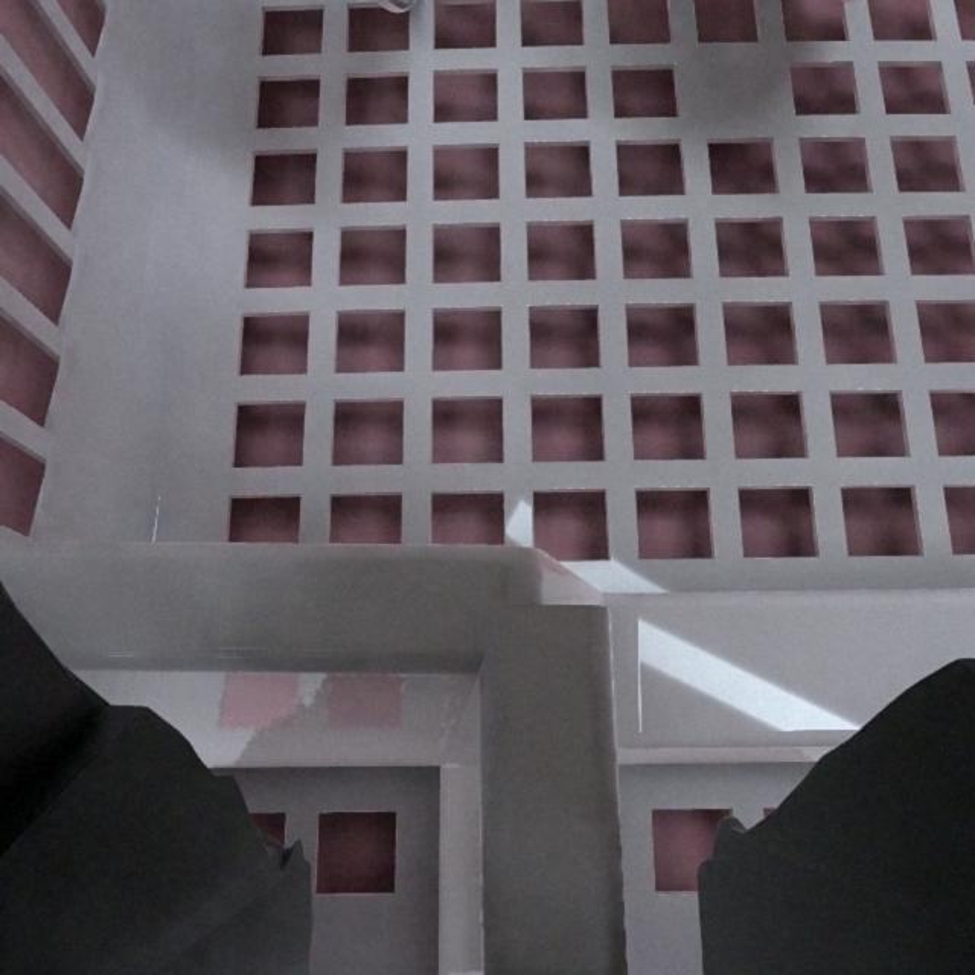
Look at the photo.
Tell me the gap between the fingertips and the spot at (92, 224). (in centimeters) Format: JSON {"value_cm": 14.2}
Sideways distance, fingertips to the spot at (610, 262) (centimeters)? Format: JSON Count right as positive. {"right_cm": 2.2}
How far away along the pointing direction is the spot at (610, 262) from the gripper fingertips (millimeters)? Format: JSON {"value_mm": 106}
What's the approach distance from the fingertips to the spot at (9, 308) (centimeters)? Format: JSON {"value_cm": 6.1}
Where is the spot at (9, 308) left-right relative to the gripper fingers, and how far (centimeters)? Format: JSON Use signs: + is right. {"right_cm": -8.1}
